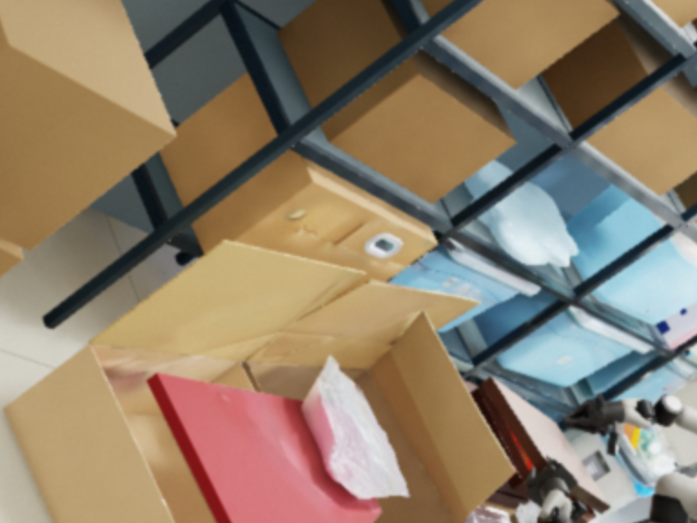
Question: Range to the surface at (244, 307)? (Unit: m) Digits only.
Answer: 3.53

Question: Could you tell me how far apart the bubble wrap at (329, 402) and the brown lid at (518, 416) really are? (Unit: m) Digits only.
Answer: 0.60

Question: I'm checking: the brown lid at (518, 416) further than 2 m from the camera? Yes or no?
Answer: yes

